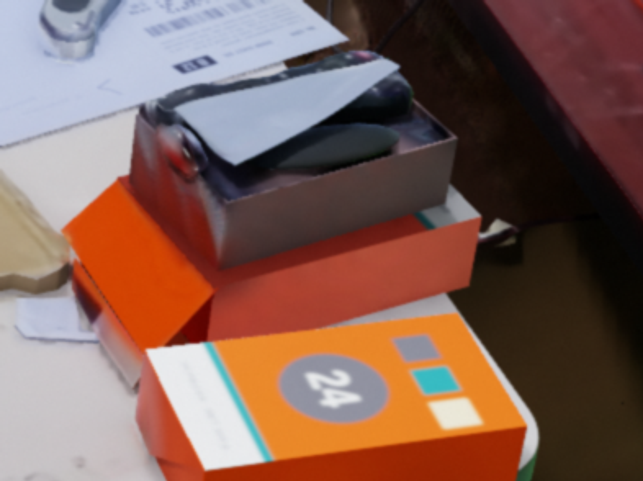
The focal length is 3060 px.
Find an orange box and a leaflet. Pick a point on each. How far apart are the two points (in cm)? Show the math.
Orange box: pixel (244, 404), depth ≈ 145.9 cm
Leaflet: pixel (252, 134), depth ≈ 153.0 cm
Gap across the image ≈ 13.5 cm
Depth gap = 153.0 - 145.9 = 7.1 cm
Distance = √(gap across the image² + depth gap²) = √(13.5² + 7.1²) = 15.3 cm
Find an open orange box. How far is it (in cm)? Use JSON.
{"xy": [308, 292], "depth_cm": 156.8}
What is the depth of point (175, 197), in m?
1.549
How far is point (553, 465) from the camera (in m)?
2.292
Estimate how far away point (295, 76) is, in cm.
159.3
